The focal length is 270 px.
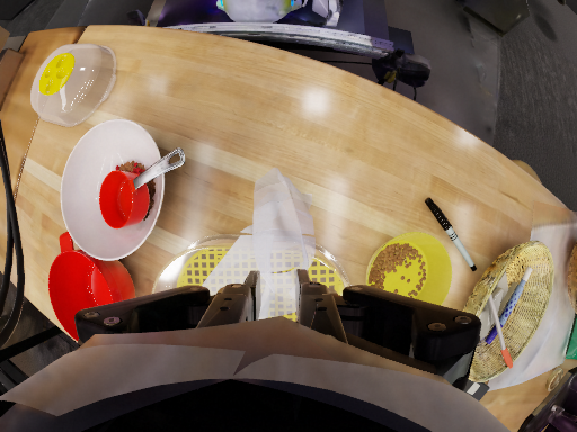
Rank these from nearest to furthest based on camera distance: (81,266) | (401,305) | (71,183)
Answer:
(401,305)
(71,183)
(81,266)

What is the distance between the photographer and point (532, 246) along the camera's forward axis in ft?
0.957

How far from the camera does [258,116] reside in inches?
13.42

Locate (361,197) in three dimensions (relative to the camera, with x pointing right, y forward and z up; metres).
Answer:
(0.095, 0.339, 0.024)

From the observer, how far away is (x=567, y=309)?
332 mm

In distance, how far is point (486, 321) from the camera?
0.312m

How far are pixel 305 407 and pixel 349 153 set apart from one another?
0.337 m

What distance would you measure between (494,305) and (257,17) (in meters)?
0.659

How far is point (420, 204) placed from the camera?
339mm

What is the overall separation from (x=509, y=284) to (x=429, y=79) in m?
1.397

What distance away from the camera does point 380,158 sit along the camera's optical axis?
0.339 m

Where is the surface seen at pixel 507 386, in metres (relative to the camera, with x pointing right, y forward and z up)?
(0.453, 0.332, -0.353)

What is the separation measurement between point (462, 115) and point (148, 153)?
1639mm

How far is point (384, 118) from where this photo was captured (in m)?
0.340

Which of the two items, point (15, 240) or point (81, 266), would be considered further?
point (81, 266)

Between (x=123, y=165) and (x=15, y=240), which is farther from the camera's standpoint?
(x=123, y=165)

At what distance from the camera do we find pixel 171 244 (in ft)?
1.118

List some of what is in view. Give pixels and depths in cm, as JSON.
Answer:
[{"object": "yellow bowl", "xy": [440, 258], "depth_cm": 30.7}, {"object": "clear lid", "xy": [91, 79], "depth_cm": 30.7}, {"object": "red measuring cup", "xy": [130, 194], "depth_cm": 31.2}, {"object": "white bowl", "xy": [106, 137], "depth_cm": 28.7}, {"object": "wicker basket", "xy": [477, 303], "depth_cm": 28.6}]
